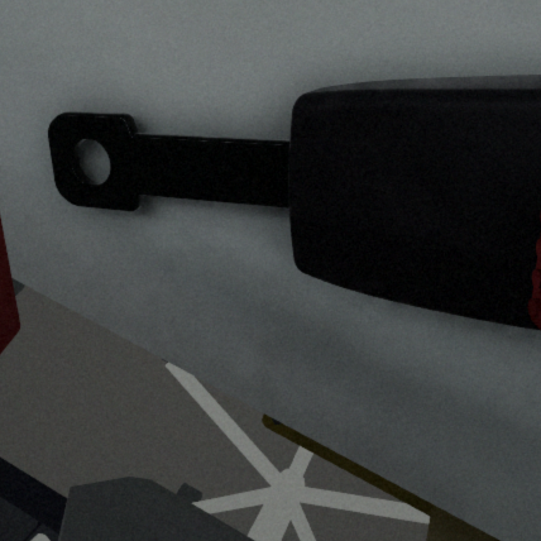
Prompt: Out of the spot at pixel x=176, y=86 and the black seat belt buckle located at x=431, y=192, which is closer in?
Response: black seat belt buckle located at x=431, y=192

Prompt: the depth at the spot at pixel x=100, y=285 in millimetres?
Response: 206

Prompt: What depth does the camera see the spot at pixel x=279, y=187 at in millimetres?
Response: 159

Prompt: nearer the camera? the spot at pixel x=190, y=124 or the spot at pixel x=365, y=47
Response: spot at pixel x=365, y=47

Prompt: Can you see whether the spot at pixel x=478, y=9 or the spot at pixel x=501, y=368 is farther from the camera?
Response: spot at pixel x=501, y=368

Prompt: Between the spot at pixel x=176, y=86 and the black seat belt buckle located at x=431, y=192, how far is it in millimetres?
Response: 83

